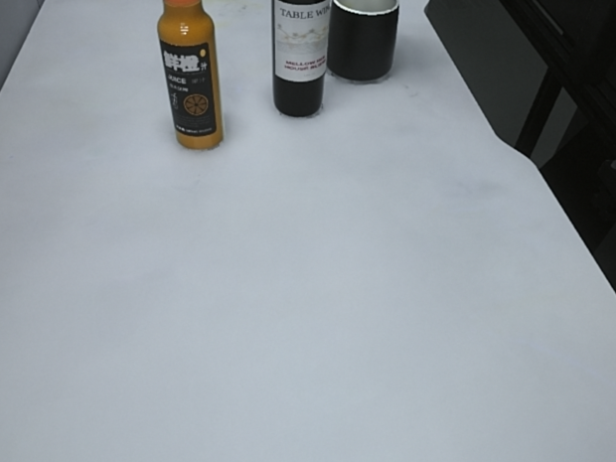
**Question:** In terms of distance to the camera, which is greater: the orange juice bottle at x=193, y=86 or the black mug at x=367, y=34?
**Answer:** The black mug

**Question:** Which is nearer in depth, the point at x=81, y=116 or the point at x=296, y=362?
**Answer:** The point at x=296, y=362

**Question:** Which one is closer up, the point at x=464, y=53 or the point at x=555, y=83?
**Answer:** The point at x=555, y=83

